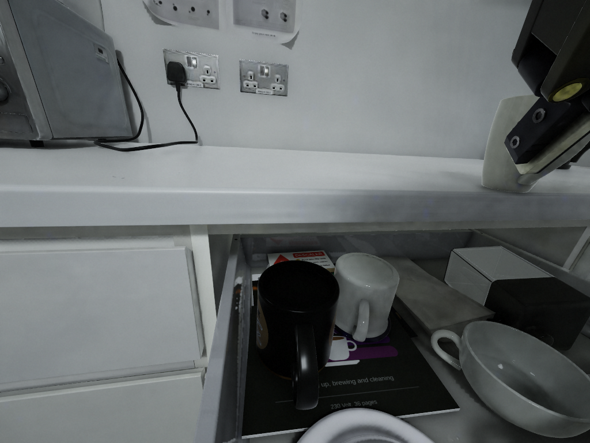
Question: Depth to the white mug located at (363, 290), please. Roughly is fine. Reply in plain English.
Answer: In camera coordinates, the white mug located at (363, 290) has a depth of 0.25 m.

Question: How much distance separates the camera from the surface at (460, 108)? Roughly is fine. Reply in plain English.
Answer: Measured from the camera, the surface at (460, 108) is 0.80 m away.

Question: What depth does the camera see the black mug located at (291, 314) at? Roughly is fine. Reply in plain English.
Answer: The camera is separated from the black mug located at (291, 314) by 0.19 m.

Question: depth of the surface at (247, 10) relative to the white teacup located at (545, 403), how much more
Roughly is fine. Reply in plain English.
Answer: Along the optical axis, the surface at (247, 10) is offset behind the white teacup located at (545, 403) by 0.37 m.

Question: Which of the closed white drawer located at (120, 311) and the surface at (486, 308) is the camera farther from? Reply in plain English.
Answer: Seen from the camera, of the closed white drawer located at (120, 311) and the surface at (486, 308) the further one is the surface at (486, 308).

